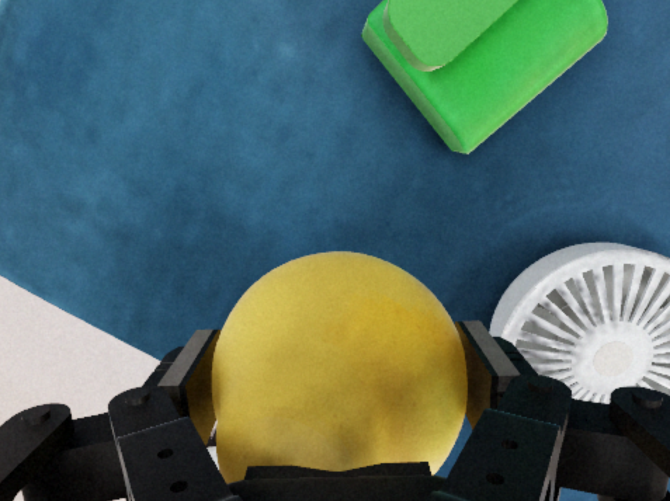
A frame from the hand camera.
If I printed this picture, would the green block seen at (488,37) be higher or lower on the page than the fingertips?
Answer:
Higher.
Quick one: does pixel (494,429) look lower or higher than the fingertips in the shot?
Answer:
Lower.
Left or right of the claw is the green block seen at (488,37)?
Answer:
Right.
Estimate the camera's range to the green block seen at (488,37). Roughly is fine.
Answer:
0.17 m.
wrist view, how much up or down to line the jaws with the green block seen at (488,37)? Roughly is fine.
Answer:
0.10 m up.
